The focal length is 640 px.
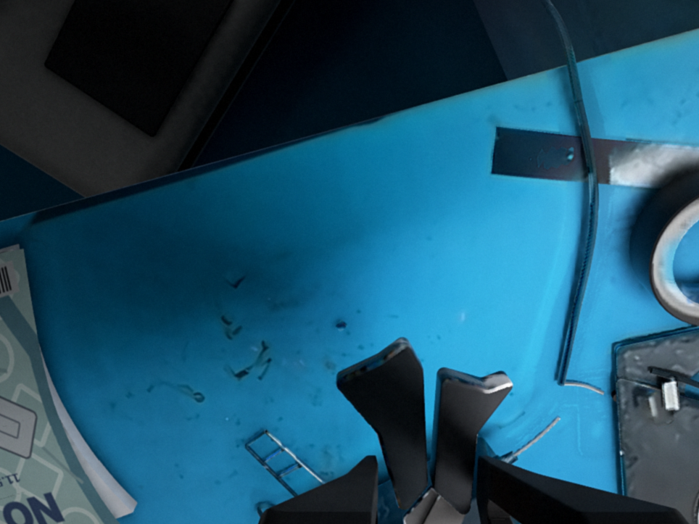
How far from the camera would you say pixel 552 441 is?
0.268m

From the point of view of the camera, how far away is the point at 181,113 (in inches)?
30.78

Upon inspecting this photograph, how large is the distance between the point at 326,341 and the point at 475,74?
2.554 ft

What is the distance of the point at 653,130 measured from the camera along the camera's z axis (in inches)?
8.47

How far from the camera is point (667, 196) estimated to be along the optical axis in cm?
21.5

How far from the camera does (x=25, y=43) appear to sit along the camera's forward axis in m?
0.755

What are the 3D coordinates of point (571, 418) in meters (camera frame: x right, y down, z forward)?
(0.092, 0.065, 0.263)

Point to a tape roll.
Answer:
(692, 201)

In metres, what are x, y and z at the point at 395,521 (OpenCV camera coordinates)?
(0.018, 0.104, 0.255)

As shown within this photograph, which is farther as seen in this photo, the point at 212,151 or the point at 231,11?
the point at 212,151

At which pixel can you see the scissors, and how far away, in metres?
(368, 382), 0.168 metres

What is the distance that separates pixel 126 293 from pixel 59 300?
0.032 m

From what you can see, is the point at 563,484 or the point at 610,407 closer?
the point at 563,484

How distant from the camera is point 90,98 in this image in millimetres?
777

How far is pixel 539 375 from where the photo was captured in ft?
0.838

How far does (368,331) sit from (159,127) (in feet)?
2.016

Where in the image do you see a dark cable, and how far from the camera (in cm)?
[592,167], 21.6 cm

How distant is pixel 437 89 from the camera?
0.952 m

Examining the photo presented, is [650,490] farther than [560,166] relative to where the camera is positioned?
Yes

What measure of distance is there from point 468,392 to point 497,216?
8.4cm
